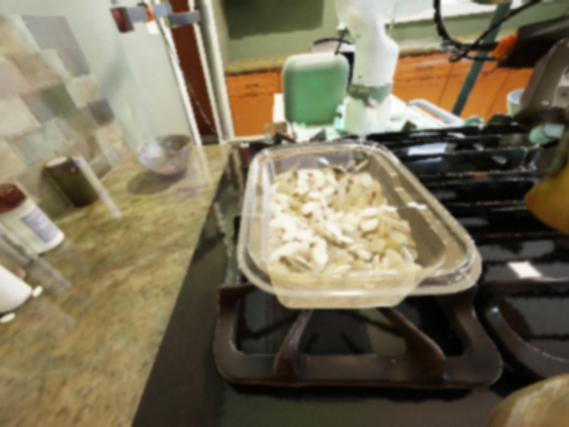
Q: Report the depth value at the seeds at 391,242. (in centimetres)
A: 18.1 cm
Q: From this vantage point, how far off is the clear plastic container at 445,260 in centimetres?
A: 14.2 cm
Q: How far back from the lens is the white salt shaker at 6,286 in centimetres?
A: 22.4 cm
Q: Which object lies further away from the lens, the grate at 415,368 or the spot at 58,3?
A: the spot at 58,3
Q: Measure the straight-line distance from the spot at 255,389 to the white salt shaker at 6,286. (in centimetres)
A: 31.4 cm
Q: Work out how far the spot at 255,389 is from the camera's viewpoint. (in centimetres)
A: 18.7 cm
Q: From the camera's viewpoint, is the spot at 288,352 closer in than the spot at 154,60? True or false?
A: true
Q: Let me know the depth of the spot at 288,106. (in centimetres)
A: 83.8 cm
